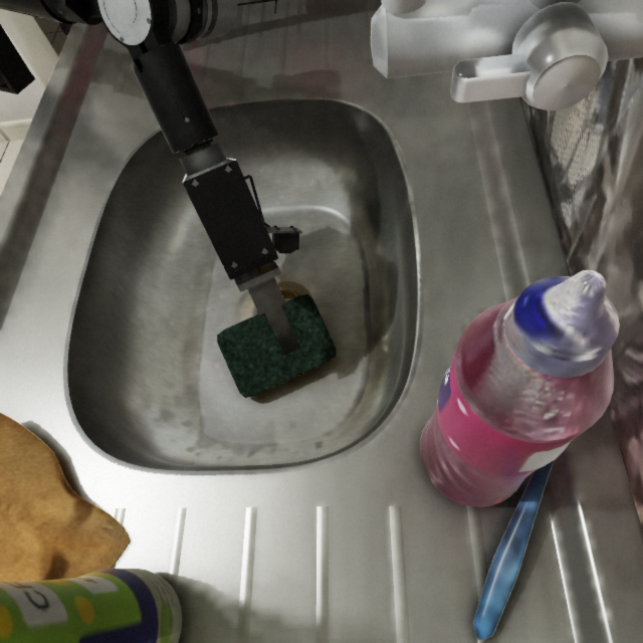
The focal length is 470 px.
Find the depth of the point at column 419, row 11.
201 mm
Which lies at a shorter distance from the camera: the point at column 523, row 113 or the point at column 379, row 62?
the point at column 379, row 62
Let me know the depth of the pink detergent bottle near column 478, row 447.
212 mm
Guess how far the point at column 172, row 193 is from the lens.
574 mm
